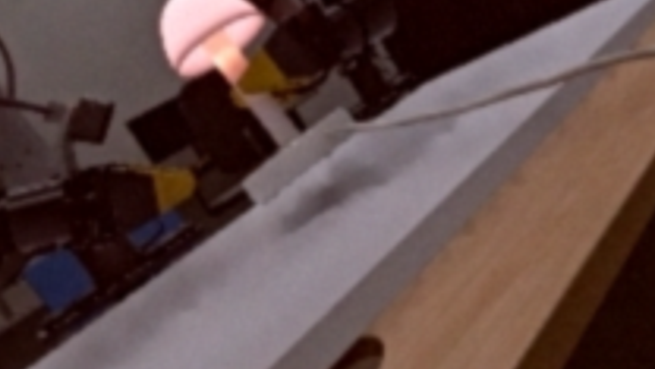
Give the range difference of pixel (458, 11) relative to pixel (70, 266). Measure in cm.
~64.9 cm
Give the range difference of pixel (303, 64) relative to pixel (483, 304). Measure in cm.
~27.4 cm
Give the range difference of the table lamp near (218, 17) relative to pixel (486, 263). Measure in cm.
~21.8 cm
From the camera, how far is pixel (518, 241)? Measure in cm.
~23.8 cm
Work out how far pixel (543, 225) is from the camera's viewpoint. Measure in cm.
~23.4 cm
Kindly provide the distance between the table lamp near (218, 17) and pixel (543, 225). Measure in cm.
~33.5 cm
